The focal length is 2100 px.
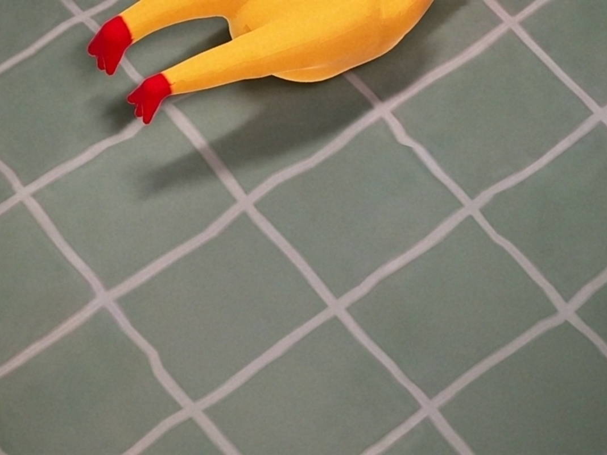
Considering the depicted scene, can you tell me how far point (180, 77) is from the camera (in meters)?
0.56

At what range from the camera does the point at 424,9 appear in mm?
578

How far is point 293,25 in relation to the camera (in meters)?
0.56

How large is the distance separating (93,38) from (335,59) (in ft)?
0.22

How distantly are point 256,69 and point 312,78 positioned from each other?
24 mm

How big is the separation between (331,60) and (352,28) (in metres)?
0.01

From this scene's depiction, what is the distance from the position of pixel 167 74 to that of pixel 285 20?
0.04 meters

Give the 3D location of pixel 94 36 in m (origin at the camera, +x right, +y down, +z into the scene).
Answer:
(-0.057, -0.052, 0.572)

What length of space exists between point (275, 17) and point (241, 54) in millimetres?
17

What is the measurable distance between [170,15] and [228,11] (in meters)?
0.02

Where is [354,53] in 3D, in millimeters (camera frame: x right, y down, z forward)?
(14, -47, 572)

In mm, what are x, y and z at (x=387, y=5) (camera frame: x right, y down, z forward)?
(23, -60, 572)

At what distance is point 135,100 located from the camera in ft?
1.84

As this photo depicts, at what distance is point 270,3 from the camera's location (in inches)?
22.49

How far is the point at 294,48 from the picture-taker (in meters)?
0.56

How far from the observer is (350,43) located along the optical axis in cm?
56.8

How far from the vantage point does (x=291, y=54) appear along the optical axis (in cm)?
56.2

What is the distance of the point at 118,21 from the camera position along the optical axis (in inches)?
22.31
